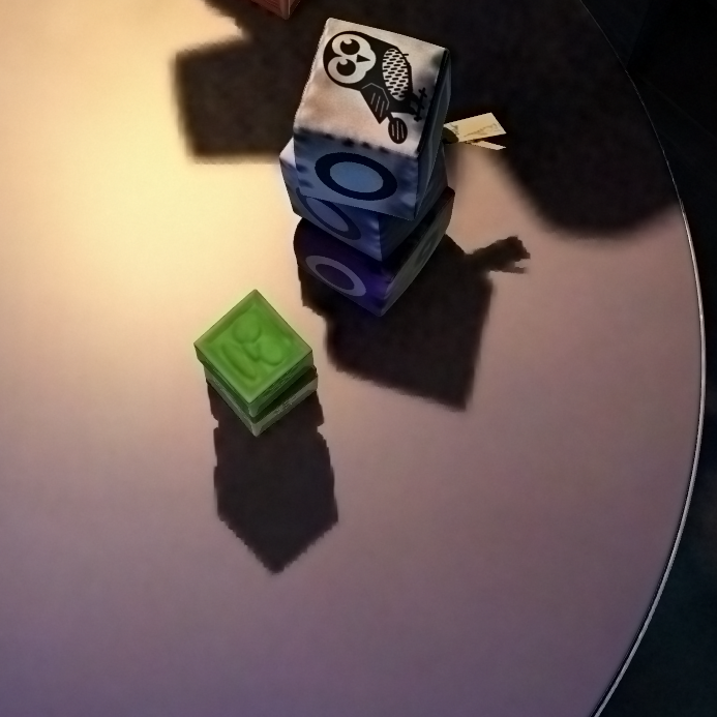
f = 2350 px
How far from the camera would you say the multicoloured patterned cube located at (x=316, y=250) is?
I'd say 5.2 feet.
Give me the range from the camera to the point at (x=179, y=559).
It's about 5.2 feet away.
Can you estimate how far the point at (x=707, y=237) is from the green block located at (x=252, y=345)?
Looks like 4.6 feet.
